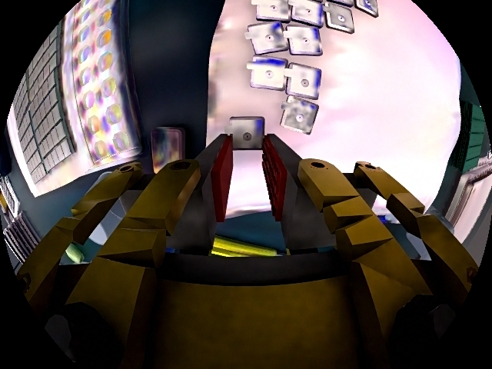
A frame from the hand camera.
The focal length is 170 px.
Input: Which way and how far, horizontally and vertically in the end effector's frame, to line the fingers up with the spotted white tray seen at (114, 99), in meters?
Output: left 0.125 m, up 0.049 m
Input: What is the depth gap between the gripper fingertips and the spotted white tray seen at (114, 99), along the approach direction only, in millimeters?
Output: 37 mm
